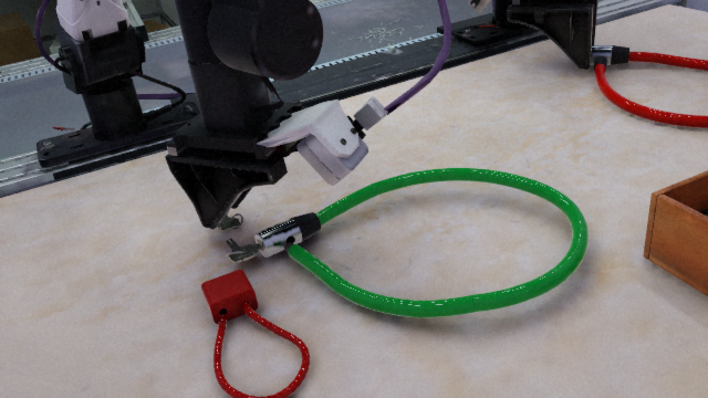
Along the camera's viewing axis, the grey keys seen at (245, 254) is 21 in out.
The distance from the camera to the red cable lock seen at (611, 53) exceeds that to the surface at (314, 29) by 15 in.
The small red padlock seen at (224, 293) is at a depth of 18 in.
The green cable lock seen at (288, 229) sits 21 in from the camera.
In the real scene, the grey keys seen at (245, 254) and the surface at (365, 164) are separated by 8 in, point to point.
